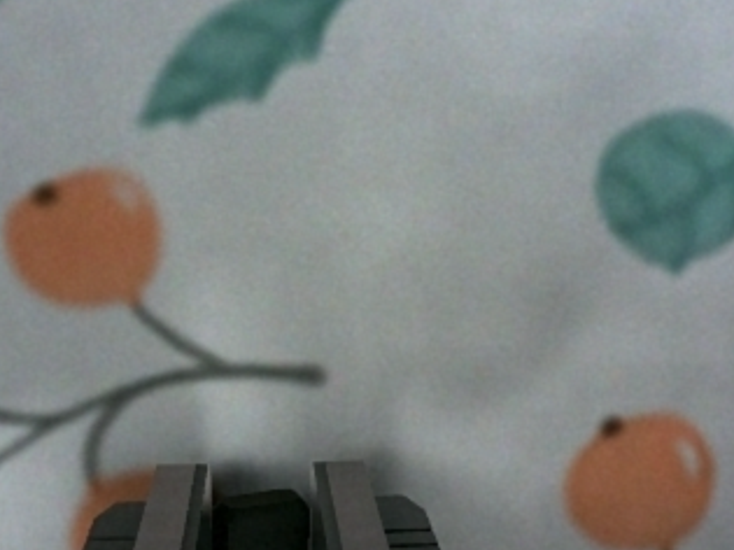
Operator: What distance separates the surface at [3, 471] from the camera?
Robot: 15.6 centimetres
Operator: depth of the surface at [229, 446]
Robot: 15.9 centimetres
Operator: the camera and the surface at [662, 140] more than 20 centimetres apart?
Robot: no
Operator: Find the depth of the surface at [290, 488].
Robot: 16.1 centimetres
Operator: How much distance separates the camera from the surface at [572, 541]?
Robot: 16.7 centimetres
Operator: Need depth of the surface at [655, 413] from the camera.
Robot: 16.5 centimetres
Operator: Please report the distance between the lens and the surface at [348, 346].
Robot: 15.8 centimetres
